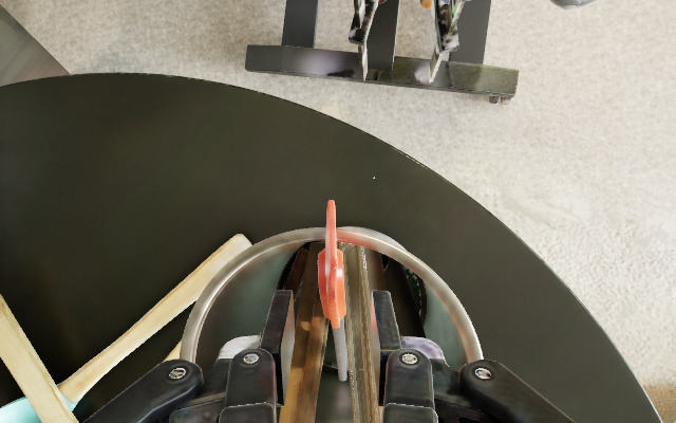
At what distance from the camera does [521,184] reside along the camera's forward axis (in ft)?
3.491

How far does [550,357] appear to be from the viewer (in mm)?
338

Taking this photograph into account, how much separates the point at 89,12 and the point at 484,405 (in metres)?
1.430

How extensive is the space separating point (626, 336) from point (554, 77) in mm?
677

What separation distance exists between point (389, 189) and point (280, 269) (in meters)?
0.111

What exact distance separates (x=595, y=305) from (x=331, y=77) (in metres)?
0.877

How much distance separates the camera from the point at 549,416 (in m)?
0.095

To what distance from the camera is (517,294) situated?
0.340m

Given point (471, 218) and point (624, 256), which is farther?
point (624, 256)

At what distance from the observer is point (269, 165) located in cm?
35.7

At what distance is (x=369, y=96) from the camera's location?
1.097 metres

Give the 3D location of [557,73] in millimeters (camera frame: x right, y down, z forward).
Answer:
(553, -348, 1050)

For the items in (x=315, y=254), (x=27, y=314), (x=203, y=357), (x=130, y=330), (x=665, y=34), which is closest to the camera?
(x=203, y=357)

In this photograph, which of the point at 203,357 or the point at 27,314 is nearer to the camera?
the point at 203,357

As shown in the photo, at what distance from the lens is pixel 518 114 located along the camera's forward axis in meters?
1.061

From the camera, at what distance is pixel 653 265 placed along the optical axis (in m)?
1.037

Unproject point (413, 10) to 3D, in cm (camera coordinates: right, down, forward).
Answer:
(19.6, -52.3, 108.2)
